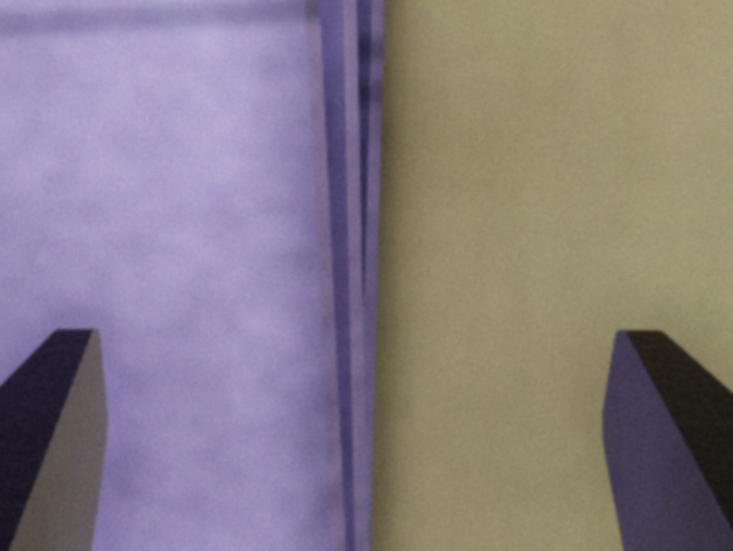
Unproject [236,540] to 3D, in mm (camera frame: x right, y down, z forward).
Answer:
(-11, 22, 142)

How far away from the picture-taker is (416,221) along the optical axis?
15.5 cm

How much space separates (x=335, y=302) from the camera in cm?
14.2

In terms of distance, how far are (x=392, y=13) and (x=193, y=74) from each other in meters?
0.025

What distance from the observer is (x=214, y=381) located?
0.139 m

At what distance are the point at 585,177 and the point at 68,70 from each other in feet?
0.162

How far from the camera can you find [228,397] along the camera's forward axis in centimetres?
14.0

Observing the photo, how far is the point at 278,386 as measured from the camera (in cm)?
13.9

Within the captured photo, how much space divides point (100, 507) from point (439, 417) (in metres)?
0.035

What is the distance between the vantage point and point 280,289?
138 millimetres

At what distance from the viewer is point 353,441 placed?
0.145 m

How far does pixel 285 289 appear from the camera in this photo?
138mm

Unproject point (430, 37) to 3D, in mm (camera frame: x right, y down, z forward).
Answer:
(6, -22, 152)

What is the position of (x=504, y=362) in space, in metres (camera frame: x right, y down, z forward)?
(0.013, 0.008, 0.158)

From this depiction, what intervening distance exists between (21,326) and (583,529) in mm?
58

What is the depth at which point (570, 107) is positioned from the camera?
15.3cm
